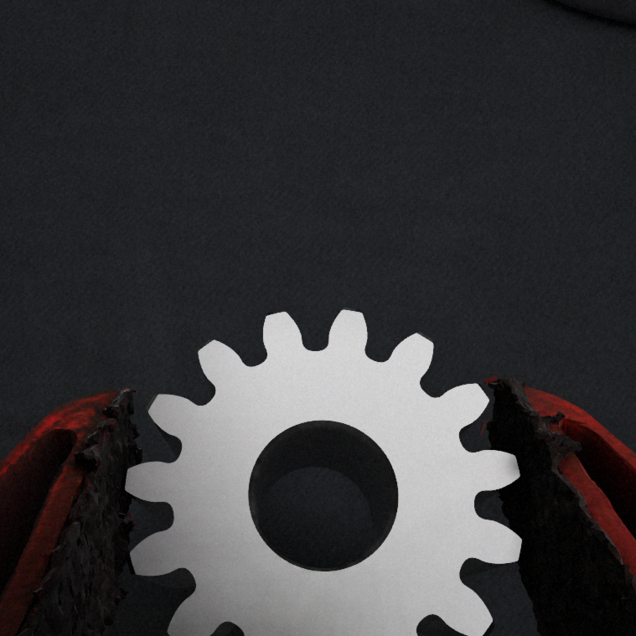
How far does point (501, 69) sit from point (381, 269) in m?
0.059

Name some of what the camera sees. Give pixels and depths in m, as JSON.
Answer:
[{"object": "silver gear", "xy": [206, 491], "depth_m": 0.085}]

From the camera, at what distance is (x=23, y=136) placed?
0.613 feet

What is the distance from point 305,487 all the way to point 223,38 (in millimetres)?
108

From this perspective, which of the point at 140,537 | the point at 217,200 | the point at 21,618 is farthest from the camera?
the point at 217,200

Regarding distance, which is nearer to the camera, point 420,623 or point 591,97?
point 420,623

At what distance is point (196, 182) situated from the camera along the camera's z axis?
18.4 centimetres

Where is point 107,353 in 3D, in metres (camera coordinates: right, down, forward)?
(-0.044, 0.007, 0.170)

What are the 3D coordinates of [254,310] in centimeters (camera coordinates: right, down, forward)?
(-1.4, -0.2, 17.4)

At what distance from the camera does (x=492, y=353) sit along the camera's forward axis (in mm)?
173

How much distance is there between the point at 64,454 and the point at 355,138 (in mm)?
120

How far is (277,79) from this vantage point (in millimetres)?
194

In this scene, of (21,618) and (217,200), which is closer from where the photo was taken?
(21,618)

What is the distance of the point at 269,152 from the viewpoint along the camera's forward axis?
0.187m

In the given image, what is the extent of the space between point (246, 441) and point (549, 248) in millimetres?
114

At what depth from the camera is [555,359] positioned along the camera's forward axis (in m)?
0.173

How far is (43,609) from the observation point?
0.201 feet

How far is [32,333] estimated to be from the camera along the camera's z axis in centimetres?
17.1
